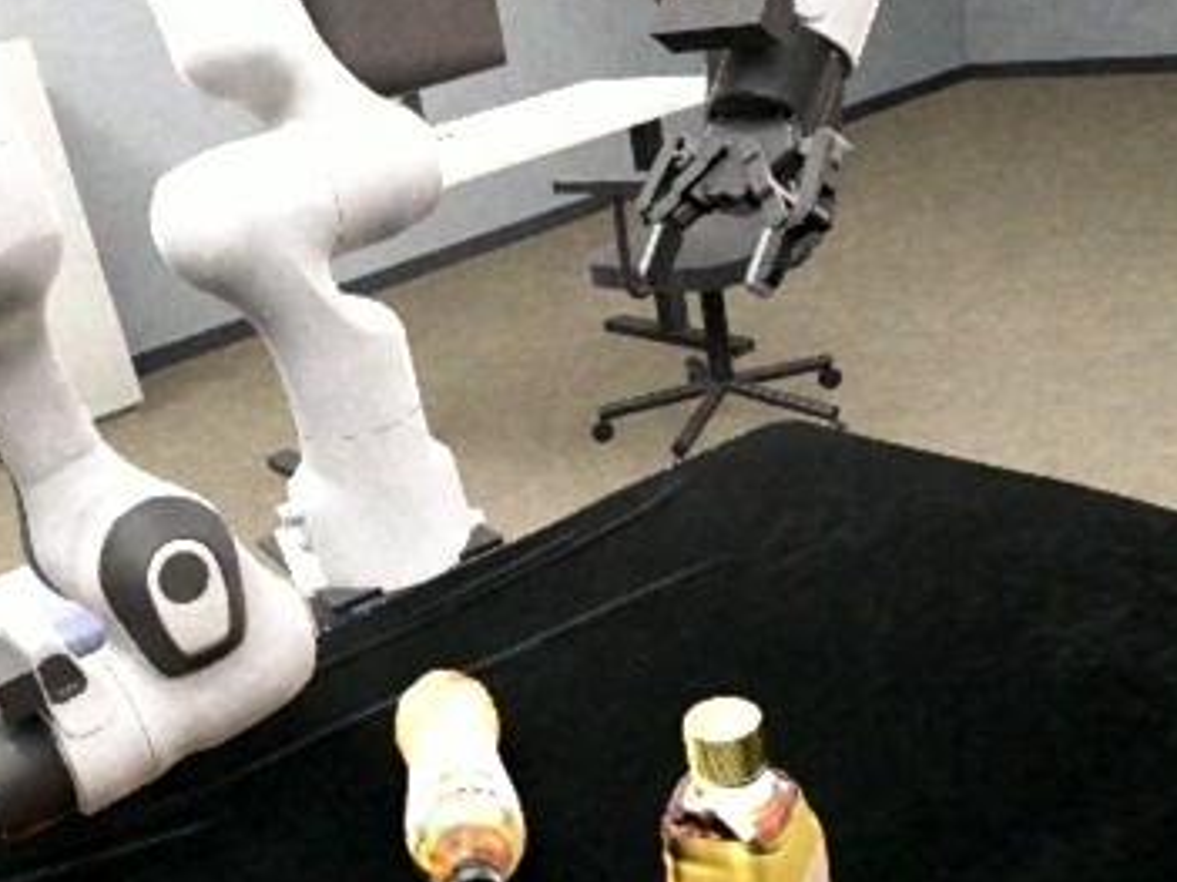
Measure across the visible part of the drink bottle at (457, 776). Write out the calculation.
True size ≈ 5.5 cm
Endpoints: (409, 784), (502, 769)
Size in pixels = √((502 - 409)² + (784 - 769)²) = 94 px
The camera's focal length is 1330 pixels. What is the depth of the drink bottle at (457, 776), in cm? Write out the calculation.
Distance = focal length · true size / size in pixels = 1330 · 5.5 / 94 = 77.8 cm
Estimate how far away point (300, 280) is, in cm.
104.7
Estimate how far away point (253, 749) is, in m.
0.97
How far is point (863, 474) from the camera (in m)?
1.18
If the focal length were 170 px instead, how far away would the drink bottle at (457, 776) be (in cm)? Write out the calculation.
Distance = focal length · true size / size in pixels = 170 · 5.5 / 94 = 9.9 cm
